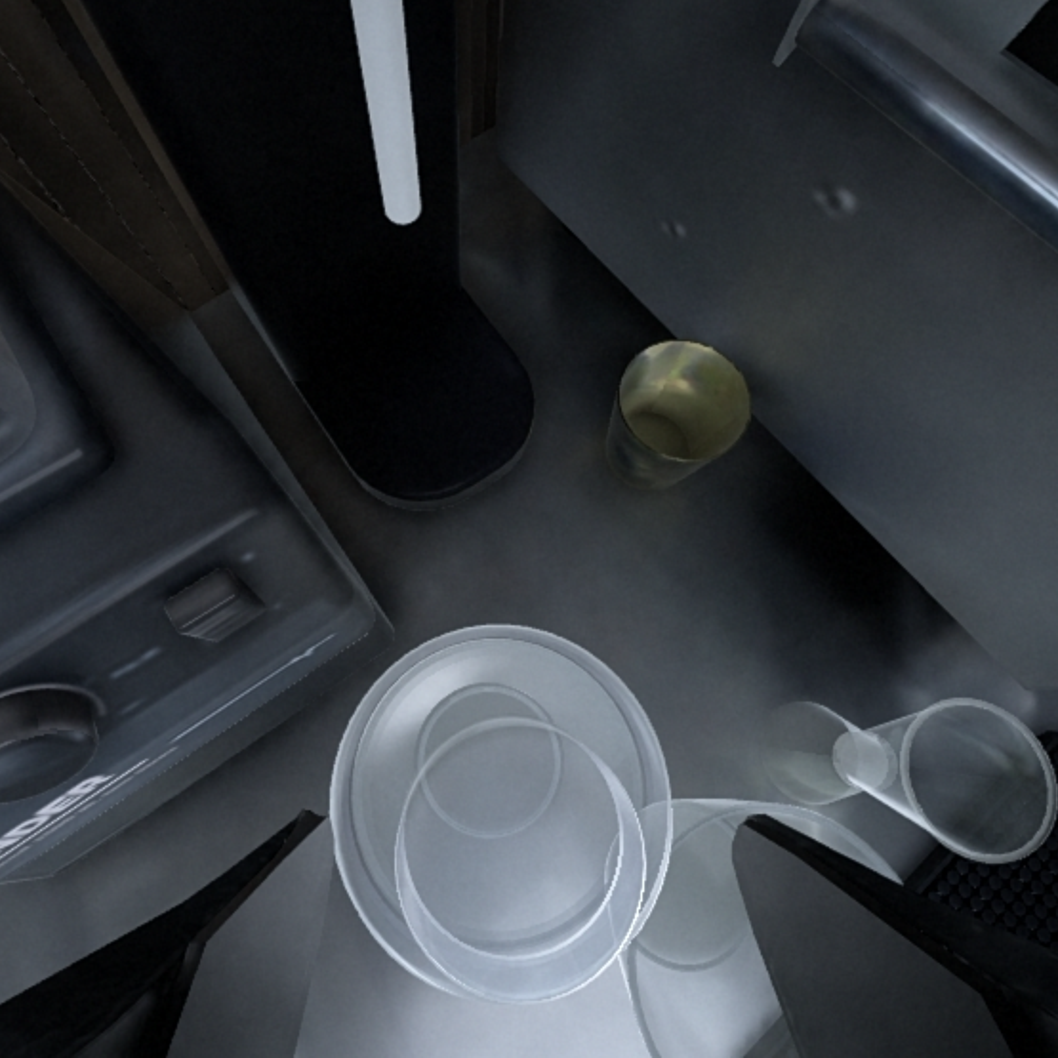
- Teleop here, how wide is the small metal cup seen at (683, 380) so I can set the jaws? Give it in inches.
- It measures about 2.7 inches.
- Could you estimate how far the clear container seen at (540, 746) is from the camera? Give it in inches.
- I'd estimate 4.4 inches.
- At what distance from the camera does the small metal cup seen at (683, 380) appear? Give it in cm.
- 31.0 centimetres.
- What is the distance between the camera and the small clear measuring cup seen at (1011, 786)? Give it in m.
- Its depth is about 0.207 metres.
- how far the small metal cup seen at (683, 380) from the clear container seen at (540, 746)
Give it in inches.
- Approximately 9.4 inches.
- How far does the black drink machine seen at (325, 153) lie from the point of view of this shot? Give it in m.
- Depth: 0.212 metres.
